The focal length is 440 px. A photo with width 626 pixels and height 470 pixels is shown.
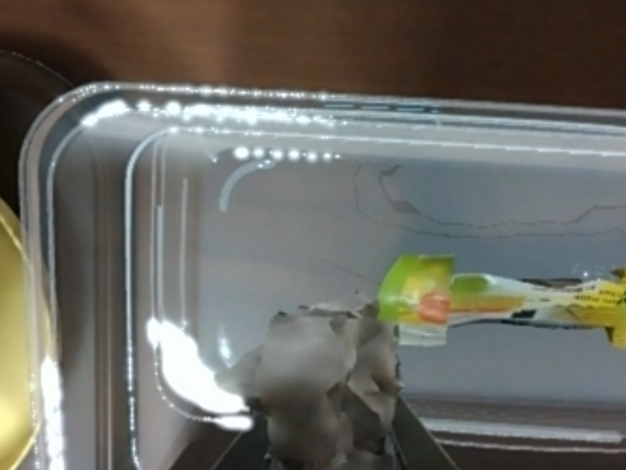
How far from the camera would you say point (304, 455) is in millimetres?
67

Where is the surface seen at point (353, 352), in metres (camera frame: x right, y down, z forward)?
(0.006, 0.017, 0.063)

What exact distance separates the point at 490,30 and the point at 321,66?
0.241ft

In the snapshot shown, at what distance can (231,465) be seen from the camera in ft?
0.21

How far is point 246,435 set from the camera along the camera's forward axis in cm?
7.3

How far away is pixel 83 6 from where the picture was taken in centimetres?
18.9

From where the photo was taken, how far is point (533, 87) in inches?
7.34

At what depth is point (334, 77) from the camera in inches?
7.46

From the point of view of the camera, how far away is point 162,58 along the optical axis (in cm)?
19.1

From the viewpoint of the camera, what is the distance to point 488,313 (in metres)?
0.19

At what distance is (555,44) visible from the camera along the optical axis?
18.3 centimetres

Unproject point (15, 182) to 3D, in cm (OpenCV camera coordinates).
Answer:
(-12.7, -2.3, 19.9)

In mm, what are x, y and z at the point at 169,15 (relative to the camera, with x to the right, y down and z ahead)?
(-59, -92, 188)
